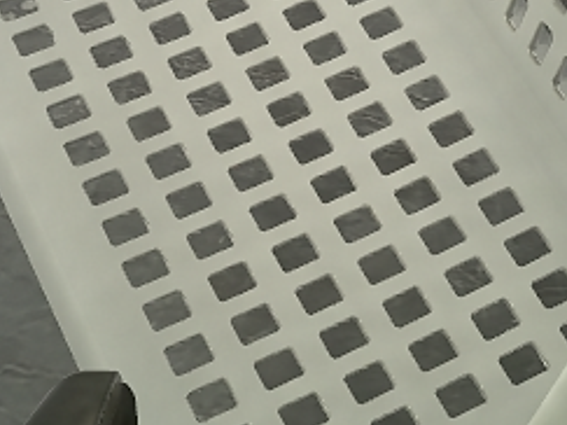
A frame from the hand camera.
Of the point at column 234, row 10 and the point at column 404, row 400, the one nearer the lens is the point at column 404, row 400.
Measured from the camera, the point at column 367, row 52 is 30.8 centimeters away.
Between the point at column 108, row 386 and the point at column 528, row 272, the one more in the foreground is the point at column 108, row 386.
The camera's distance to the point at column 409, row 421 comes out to 34.2 centimeters.
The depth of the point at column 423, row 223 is 28.7 centimeters.
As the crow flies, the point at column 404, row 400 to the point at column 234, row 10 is 22.3 centimeters.
